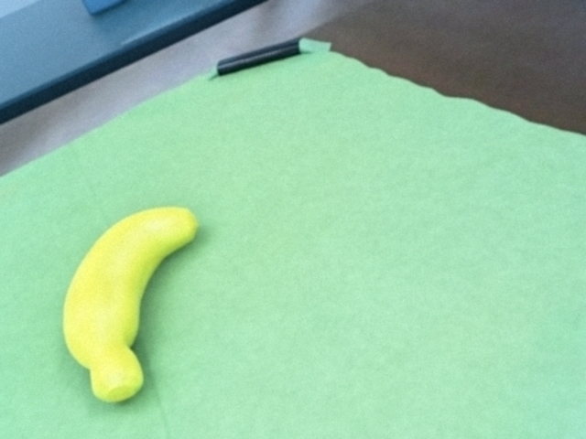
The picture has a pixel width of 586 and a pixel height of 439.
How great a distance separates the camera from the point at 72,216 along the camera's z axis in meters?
0.235

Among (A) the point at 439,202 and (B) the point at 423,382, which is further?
(A) the point at 439,202

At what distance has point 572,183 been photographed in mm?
148

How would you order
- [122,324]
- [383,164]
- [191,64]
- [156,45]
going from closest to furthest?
1. [122,324]
2. [383,164]
3. [191,64]
4. [156,45]

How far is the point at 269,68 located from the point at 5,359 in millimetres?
197

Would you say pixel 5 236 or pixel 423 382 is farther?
pixel 5 236

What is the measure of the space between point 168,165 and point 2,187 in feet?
0.369

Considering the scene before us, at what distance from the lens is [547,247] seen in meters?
0.133

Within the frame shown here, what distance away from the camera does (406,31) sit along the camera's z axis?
27.8 centimetres

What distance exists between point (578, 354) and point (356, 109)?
140mm

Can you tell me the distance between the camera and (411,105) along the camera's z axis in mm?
211

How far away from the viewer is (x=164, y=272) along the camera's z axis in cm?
18.0

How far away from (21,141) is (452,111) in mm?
283

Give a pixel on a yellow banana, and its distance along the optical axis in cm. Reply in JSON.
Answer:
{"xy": [94, 294], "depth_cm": 14.8}

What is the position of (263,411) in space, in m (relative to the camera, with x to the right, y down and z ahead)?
(-0.007, 0.044, 0.124)

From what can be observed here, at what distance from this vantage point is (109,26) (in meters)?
0.552

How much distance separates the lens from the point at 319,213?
0.176 m

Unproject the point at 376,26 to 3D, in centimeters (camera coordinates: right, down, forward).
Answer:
(4.7, -10.7, 29.7)
